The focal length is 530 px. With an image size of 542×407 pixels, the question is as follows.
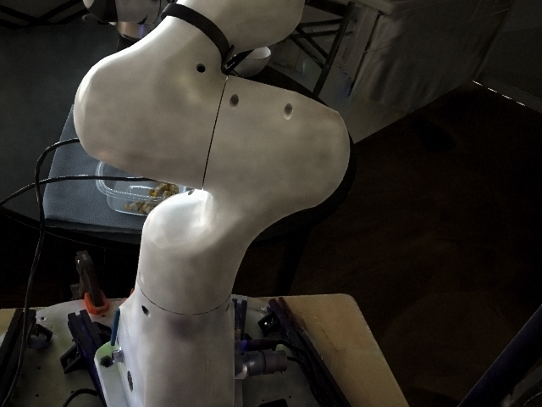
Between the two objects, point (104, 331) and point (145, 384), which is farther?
point (104, 331)

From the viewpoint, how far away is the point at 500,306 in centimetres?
225.4

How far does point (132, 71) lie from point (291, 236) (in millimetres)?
678

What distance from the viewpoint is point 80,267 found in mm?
798

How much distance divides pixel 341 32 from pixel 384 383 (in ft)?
5.52

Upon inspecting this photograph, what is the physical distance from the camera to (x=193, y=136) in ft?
1.46

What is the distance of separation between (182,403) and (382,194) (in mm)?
2297

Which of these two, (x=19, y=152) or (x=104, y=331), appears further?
(x=19, y=152)

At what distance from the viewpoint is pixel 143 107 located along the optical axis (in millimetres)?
441

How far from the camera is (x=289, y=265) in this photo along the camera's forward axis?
1.70 metres

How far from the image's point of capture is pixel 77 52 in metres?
1.49

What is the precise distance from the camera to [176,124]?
17.46 inches

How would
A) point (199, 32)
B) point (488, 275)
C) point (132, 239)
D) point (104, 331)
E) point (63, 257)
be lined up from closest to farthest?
point (199, 32) < point (104, 331) < point (132, 239) < point (63, 257) < point (488, 275)

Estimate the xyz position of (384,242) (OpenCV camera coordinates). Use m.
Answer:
(0.514, 0.179, 2.411)

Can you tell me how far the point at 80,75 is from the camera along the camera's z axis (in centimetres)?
138.7

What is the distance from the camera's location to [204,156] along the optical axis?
45.3 cm

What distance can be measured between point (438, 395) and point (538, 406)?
92.3 cm

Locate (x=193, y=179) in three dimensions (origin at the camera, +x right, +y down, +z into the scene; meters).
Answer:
(-0.069, -0.021, 0.472)

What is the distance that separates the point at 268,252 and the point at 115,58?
173.5 centimetres

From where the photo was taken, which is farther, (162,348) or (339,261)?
(339,261)

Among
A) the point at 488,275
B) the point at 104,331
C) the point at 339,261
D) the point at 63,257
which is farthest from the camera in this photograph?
the point at 488,275

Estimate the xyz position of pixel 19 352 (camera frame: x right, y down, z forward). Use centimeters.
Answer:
(-31.2, 18.4, 65.6)

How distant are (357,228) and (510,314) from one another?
733 mm
